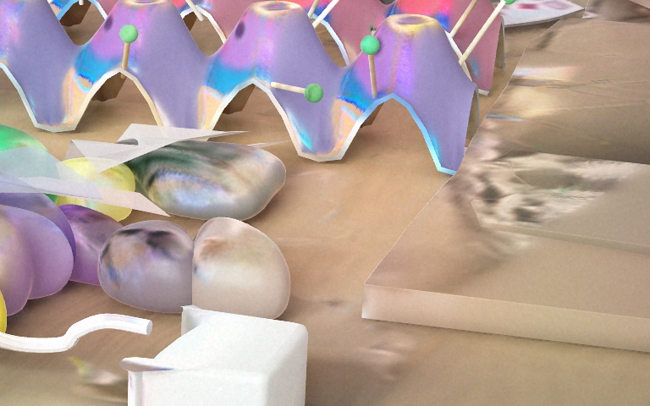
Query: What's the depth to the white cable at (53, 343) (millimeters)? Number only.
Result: 648
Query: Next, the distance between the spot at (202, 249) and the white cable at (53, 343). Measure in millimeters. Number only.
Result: 72
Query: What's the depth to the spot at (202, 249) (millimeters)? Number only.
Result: 706
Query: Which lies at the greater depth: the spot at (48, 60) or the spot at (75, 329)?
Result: spot at (48, 60)
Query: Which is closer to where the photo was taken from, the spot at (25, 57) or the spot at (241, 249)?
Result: spot at (241, 249)
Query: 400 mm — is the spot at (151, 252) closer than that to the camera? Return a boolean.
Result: false
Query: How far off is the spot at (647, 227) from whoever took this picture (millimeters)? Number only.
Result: 770
